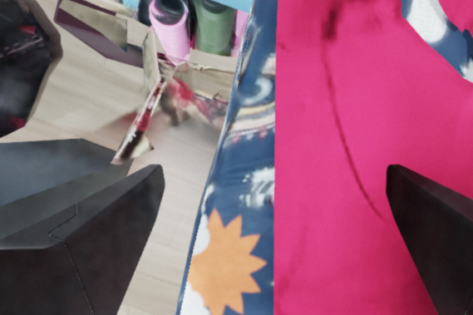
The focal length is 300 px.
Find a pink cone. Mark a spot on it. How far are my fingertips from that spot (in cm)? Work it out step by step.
Where the fingertips would meet: at (274, 176), depth ≈ 11.9 cm
Pink cone: at (166, 11), depth ≈ 51.8 cm
Ahead = object depth - fingertip depth = 51.8 - 11.9 = 39.9 cm
Right of the fingertips ≈ -17.2 cm
Down from the fingertips ≈ -24.5 cm
Straight-line distance = √(ahead² + right² + down²) = √(39.9² + (-17.2)² + (-24.5)²) = 49.9 cm
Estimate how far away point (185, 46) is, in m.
0.565
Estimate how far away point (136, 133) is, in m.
0.547
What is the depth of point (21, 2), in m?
0.492
